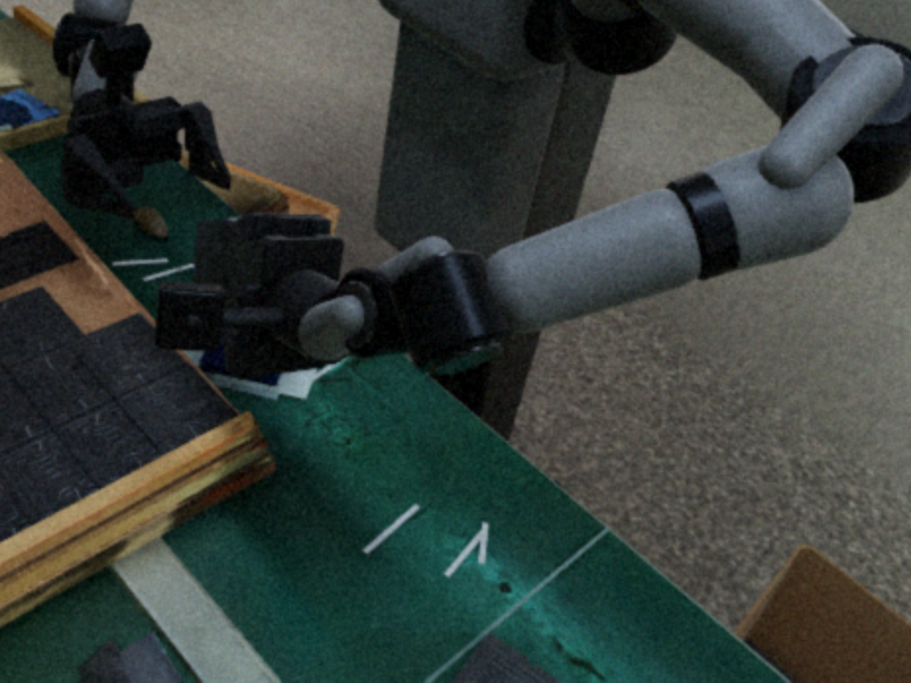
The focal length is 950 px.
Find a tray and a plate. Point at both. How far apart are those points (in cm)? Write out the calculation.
Tray: at (201, 504), depth ≈ 75.3 cm
Plate: at (48, 378), depth ≈ 77.8 cm
Difference in the image plane ≈ 16.6 cm
Depth difference = 77.8 - 75.3 = 2.5 cm
Straight-line distance = sqrt(difference in the image plane^2 + depth difference^2) = sqrt(16.6^2 + 2.5^2) = 16.8 cm
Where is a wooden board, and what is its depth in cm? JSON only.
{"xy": [81, 288], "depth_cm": 86.5}
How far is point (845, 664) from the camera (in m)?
1.465
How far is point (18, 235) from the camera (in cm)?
90.3
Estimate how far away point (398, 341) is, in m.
0.596
